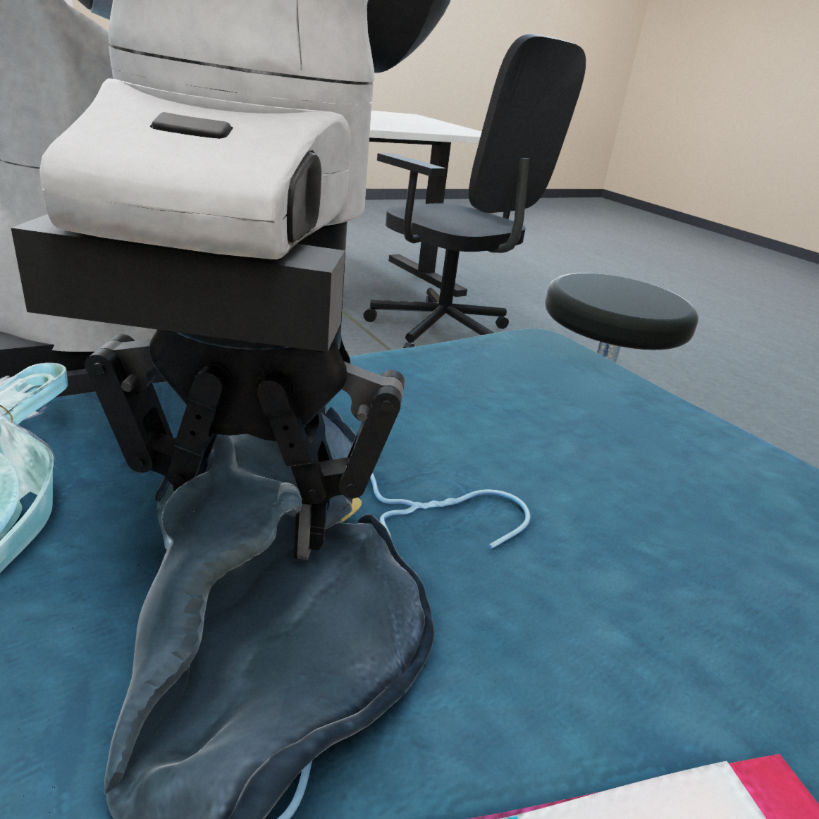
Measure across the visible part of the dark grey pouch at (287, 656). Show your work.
True span ≈ 12.5 cm
Endpoints: (136, 630), (415, 679)
Span in the image = √((415 − 136)² + (679 − 630)²) = 283 px
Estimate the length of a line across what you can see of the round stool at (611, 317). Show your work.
True span ≈ 31.3 cm
Endpoints: (544, 301), (692, 337)
Span in the image = √((692 − 544)² + (337 − 301)²) = 152 px
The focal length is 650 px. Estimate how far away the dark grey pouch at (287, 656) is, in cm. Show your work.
Depth = focal length × true span ÷ span in the image = 650 × 12.5 ÷ 283 = 28.7 cm
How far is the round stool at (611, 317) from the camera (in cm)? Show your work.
Depth = focal length × true span ÷ span in the image = 650 × 31.3 ÷ 152 = 133.8 cm
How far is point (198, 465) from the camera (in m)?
0.299
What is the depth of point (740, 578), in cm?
42.6
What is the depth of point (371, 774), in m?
0.277
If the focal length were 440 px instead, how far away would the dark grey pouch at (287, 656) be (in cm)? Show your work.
Depth = focal length × true span ÷ span in the image = 440 × 12.5 ÷ 283 = 19.4 cm
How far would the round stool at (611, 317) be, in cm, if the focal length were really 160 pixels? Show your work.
Depth = focal length × true span ÷ span in the image = 160 × 31.3 ÷ 152 = 32.9 cm
